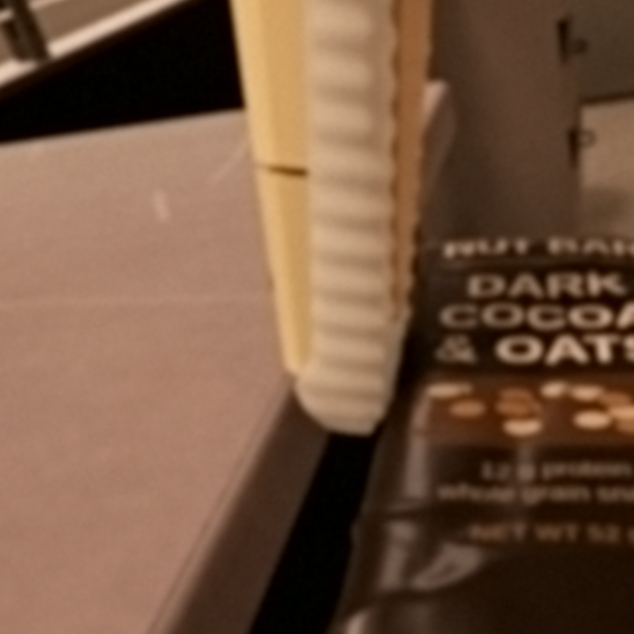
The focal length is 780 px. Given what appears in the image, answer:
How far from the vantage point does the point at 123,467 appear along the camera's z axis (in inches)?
6.60

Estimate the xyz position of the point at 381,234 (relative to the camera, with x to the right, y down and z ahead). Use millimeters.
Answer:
(11, -13, 123)

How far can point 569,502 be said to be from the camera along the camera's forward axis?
0.348 ft

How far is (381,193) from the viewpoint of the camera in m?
0.121

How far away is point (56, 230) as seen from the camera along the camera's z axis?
0.316 metres

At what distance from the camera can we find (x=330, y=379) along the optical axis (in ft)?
0.446

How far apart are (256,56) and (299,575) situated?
0.381m

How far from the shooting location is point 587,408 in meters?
0.123

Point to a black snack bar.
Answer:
(553, 555)

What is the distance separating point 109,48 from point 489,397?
1507 mm

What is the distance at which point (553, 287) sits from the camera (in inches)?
6.28

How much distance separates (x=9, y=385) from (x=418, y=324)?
11.4cm

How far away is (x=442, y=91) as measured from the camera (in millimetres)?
363

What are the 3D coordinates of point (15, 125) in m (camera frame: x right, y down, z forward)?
(-0.424, -0.272, 1.274)

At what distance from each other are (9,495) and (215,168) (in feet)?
0.633
